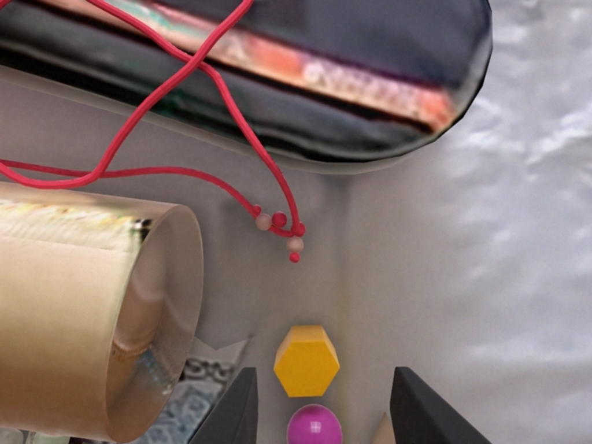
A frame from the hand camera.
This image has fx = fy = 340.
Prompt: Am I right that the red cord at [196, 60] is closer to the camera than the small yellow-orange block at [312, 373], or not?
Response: Yep

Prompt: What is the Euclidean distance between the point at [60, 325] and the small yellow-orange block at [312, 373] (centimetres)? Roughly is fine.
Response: 8 centimetres

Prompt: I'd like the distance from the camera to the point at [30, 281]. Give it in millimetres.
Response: 71 millimetres

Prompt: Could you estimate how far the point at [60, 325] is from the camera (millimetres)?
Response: 69 millimetres

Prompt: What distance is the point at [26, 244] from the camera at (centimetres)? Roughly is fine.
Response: 7 centimetres

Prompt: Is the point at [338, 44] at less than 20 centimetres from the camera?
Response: Yep

